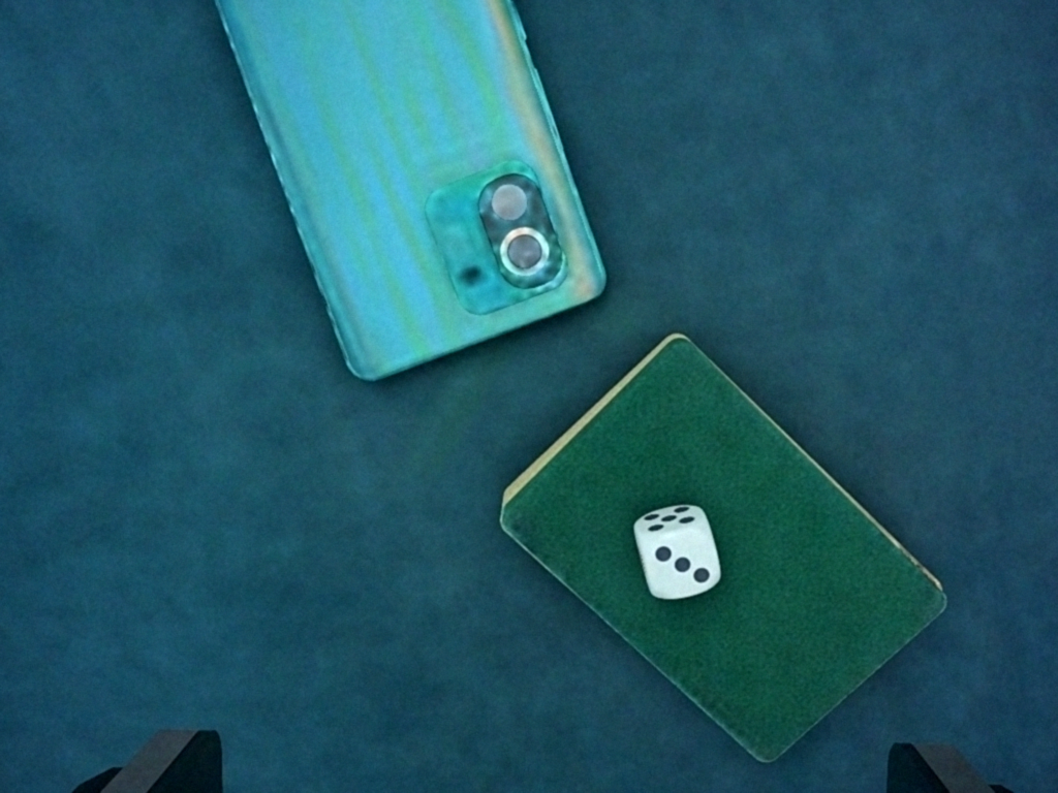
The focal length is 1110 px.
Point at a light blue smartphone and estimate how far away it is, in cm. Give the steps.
Pixel: (411, 95)
Edges: (285, 194), (546, 99)
Apparent size = √((546 - 285)² + (194 - 99)²) = 278 px
True size ≈ 6.9 cm
Distance = focal length × true size / apparent size = 1110 × 6.9 / 278 = 27.6 cm
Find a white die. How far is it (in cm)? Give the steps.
Pixel: (688, 562)
Edges: (667, 508), (689, 596)
Apparent size = √((689 - 667)² + (596 - 508)²) = 91 px
True size ≈ 2.3 cm
Distance = focal length × true size / apparent size = 1110 × 2.3 / 91 = 28.1 cm
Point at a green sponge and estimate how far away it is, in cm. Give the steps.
Pixel: (738, 641)
Edges: (580, 419), (857, 687)
Apparent size = √((857 - 580)² + (687 - 419)²) = 385 px
True size ≈ 10.4 cm
Distance = focal length × true size / apparent size = 1110 × 10.4 / 385 = 30.0 cm
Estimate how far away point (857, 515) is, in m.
0.281
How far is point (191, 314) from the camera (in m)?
0.292
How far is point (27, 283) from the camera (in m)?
0.289
